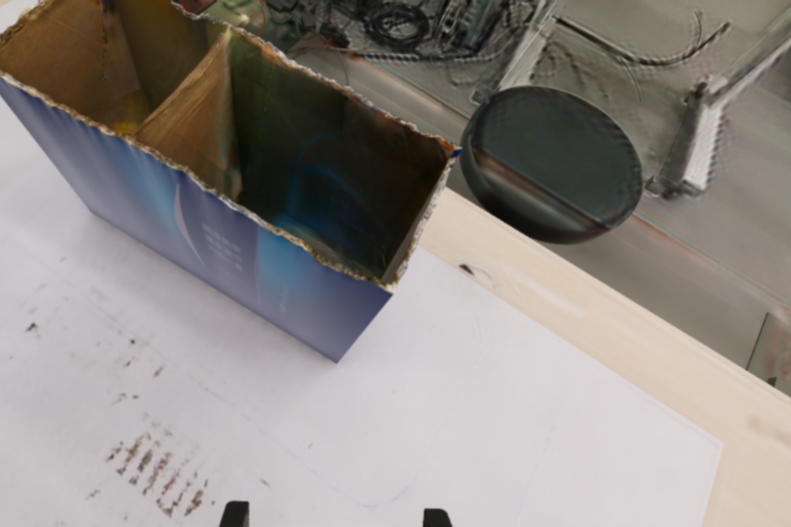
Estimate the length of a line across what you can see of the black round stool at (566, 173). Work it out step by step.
Real span: about 30.6 cm
Endpoints: (471, 116), (632, 213)
Span in pixels = sqrt((632 - 471)^2 + (213 - 116)^2) = 188 px
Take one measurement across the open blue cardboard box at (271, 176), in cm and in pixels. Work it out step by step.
Real span: about 27.3 cm
Endpoints: (17, 21), (408, 261)
Span in pixels = sqrt((408 - 17)^2 + (261 - 21)^2) = 459 px
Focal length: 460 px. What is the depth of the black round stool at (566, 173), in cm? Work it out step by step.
Depth = focal length * real span / span in pixels = 460 * 30.6 / 188 = 74.9 cm
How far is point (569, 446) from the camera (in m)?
0.352
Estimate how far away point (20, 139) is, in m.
0.415
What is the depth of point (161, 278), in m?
0.374
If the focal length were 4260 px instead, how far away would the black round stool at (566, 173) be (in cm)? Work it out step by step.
Depth = focal length * real span / span in pixels = 4260 * 30.6 / 188 = 693.4 cm
